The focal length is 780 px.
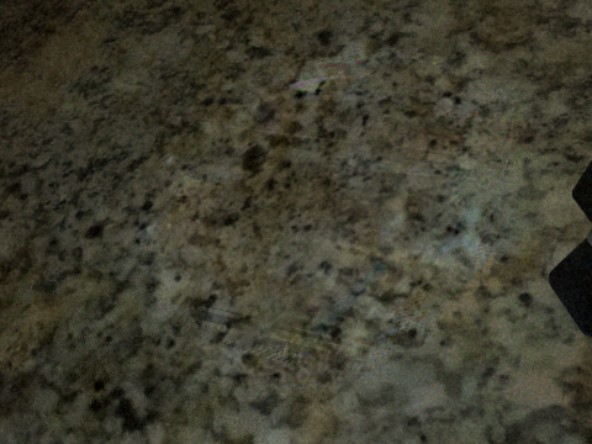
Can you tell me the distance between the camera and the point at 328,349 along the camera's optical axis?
0.971 ft

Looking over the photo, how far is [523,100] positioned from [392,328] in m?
0.12

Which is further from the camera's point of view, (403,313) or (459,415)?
(403,313)

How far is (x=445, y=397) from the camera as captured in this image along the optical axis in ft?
0.89

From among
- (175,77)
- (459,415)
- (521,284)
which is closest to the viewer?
(459,415)

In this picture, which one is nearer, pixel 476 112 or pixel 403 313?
pixel 403 313

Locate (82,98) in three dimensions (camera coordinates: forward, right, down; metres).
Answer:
(0.427, -0.116, -0.067)

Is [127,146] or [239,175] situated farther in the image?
[127,146]

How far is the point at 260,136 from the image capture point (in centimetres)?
37.0

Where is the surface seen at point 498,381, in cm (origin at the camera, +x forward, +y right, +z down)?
(26.8, 7.0, 5.5)

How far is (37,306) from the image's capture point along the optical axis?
0.35m

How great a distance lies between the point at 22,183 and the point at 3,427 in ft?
0.43

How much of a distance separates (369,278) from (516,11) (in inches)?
6.05

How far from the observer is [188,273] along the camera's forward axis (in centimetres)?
33.7

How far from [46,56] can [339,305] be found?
25.8 cm

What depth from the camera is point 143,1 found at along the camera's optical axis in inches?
18.13

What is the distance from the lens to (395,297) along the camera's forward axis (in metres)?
0.30

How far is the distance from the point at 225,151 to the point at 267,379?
0.12 m

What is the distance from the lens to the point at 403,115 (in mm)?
350

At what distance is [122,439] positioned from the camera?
302mm

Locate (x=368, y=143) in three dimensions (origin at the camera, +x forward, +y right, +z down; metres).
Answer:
(0.347, 0.032, -0.035)

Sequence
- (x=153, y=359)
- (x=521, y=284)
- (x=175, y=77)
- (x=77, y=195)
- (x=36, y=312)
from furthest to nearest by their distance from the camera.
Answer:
(x=175, y=77) > (x=77, y=195) > (x=36, y=312) > (x=153, y=359) > (x=521, y=284)

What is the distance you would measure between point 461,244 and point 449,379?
2.20 inches
